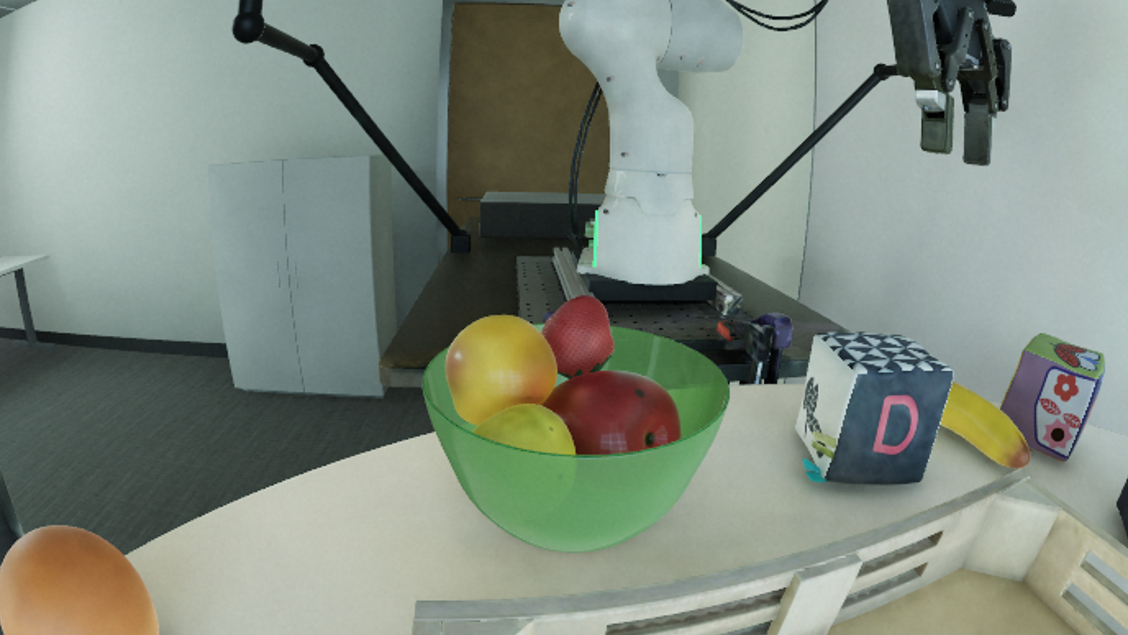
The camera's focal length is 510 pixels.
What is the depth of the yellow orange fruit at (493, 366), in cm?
26.4
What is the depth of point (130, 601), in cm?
10.9
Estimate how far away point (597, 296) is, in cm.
63.7
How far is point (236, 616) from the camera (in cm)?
16.3
